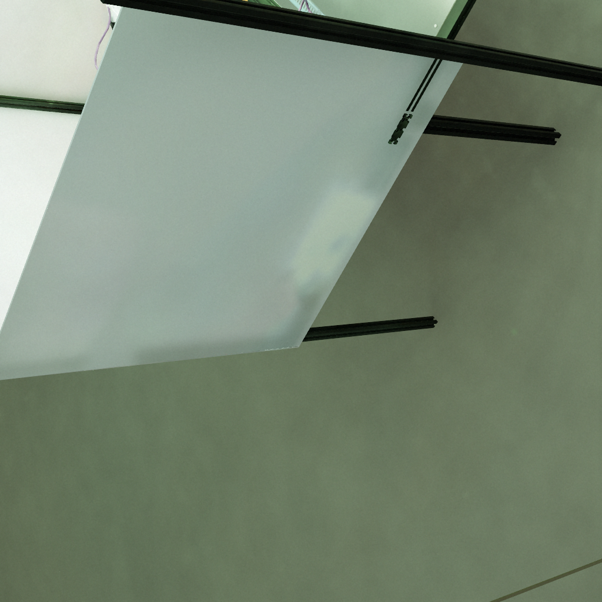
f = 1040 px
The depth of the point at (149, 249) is 2.5 m.
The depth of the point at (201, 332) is 2.8 m.
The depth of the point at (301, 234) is 2.8 m.
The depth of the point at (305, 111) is 2.5 m.
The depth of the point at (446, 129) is 2.9 m.
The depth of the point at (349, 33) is 2.3 m.
